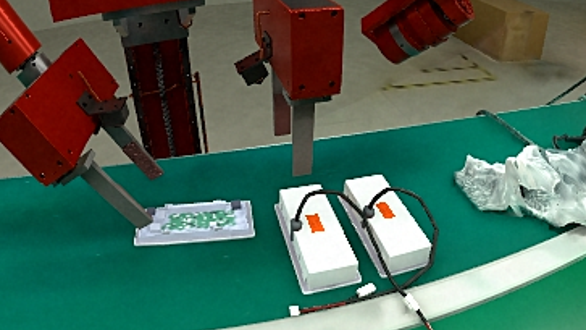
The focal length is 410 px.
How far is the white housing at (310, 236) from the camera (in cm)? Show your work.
True span ≈ 5.4 cm
Endpoints: (292, 243), (340, 226)
Apparent span = sqrt((340 - 292)^2 + (243 - 226)^2) = 51 px
Depth = focal length * true span / apparent span = 410 * 5.4 / 51 = 43.4 cm
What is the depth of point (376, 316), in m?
0.343
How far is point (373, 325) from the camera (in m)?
0.334
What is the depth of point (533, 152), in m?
0.443
